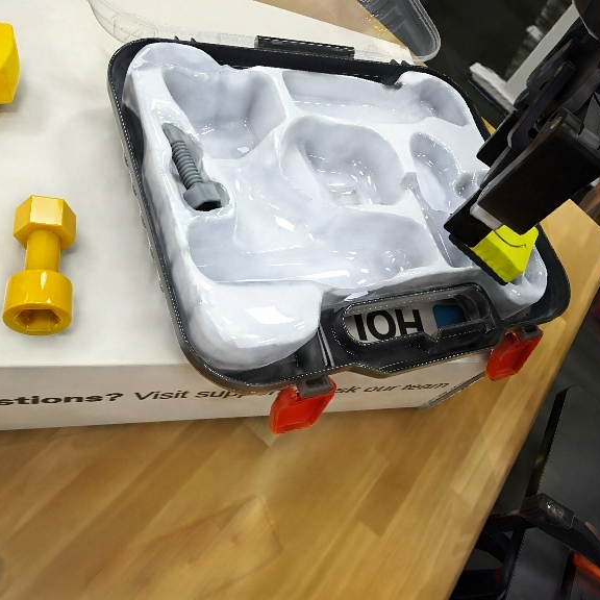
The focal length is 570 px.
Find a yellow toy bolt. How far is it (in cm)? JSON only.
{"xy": [34, 292], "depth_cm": 25.8}
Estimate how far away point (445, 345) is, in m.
0.346
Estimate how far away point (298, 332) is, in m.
0.278
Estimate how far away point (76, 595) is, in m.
0.331
